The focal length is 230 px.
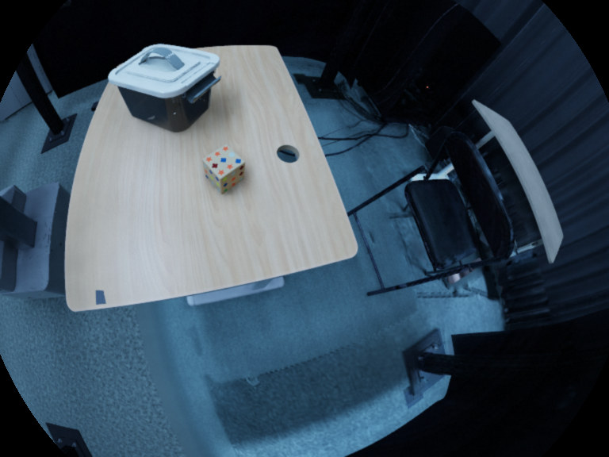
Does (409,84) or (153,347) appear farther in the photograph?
(409,84)

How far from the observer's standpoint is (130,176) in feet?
1.18

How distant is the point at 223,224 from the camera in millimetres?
384

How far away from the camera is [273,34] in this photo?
3.756 feet

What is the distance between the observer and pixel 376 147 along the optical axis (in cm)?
144.1

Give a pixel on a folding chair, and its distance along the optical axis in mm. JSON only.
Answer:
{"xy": [433, 213], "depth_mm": 760}

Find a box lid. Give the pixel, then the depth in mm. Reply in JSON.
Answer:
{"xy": [169, 80], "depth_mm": 307}

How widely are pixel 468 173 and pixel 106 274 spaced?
35.05 inches

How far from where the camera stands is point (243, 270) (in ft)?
1.20

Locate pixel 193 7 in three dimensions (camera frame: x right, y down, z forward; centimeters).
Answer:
(-66.9, -132.7, 77.6)

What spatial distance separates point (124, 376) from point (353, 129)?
192.4 cm

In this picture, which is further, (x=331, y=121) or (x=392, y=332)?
(x=331, y=121)

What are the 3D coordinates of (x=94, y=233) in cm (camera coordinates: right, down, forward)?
(-40.1, 1.0, 30.3)

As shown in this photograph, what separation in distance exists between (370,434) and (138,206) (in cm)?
133.8

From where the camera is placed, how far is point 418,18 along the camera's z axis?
2.874ft

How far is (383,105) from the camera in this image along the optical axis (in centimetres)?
147.0

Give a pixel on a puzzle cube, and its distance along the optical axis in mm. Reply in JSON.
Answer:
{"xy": [224, 171], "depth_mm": 358}

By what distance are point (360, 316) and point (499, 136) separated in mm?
1041

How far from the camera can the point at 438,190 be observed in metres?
0.82

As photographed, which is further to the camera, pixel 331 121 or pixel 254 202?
pixel 331 121
